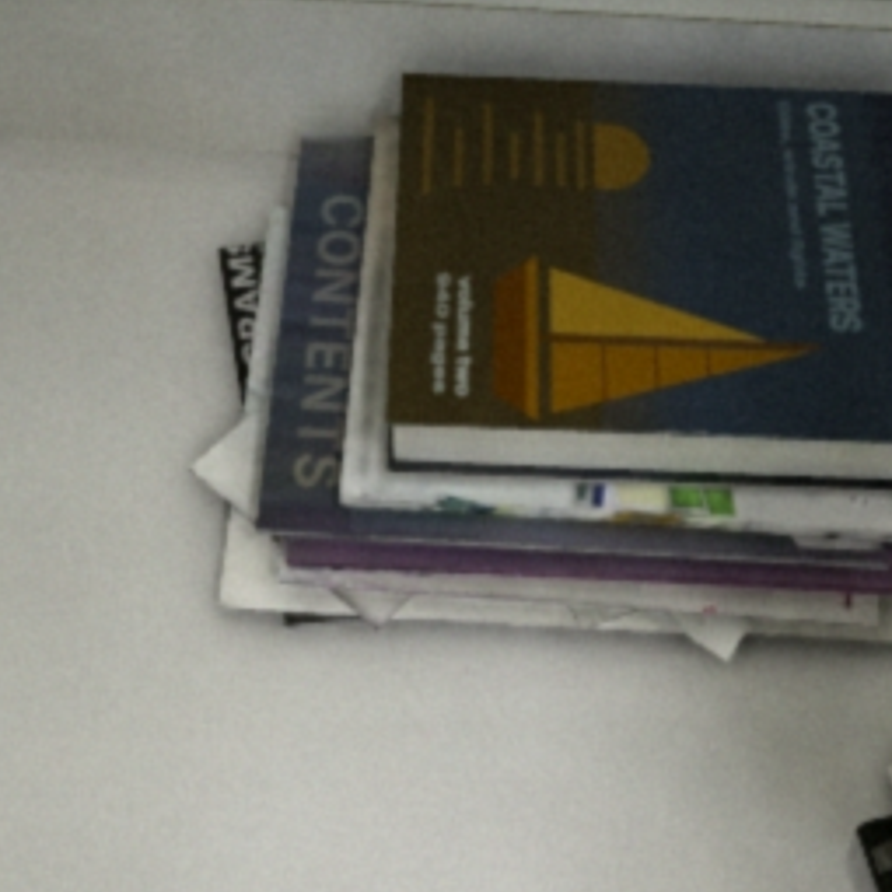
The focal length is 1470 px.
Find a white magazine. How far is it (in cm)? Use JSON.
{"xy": [561, 592], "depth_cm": 63.8}
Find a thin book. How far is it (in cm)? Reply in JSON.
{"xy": [526, 501], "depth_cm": 62.8}
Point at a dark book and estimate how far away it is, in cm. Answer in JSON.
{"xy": [774, 222], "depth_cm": 65.2}
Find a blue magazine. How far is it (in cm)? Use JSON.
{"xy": [295, 459], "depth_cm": 64.1}
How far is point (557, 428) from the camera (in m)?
0.599
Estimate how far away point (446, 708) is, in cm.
63.7
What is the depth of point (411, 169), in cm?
65.3
